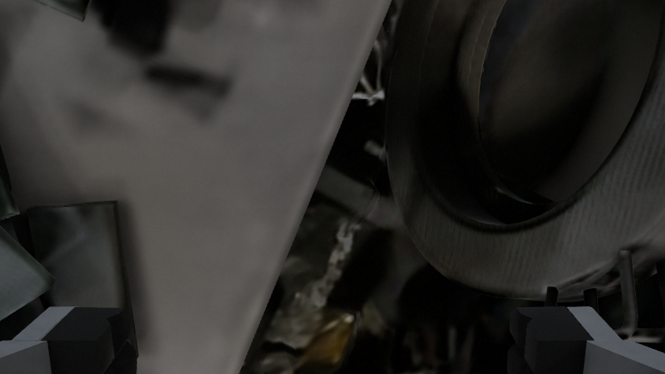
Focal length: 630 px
How far must the end effector travel sideways and vertically to aim directly at the spot at 91,66? Spell it out. Eighty-seven millimetres left, forty-nine millimetres up.
Work out how far left or right the spot at 254,54 is from the claw. Spell it out. Twenty-nine millimetres left.
How far off are the gripper fingertips from the spot at 237,102? Spell it out. One hundred thirty-three millimetres.
